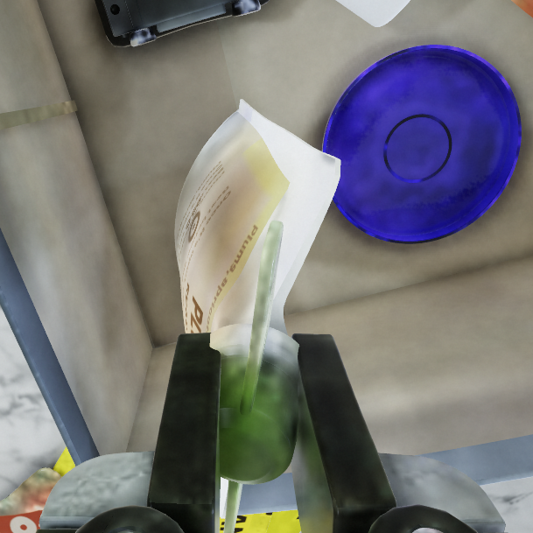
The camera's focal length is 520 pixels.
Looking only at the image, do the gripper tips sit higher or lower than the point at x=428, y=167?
Lower
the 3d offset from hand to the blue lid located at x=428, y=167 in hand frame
Right by 8.7 centimeters, up by 0.4 centimeters, forward by 15.8 centimeters
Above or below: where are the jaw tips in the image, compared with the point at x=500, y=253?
Below
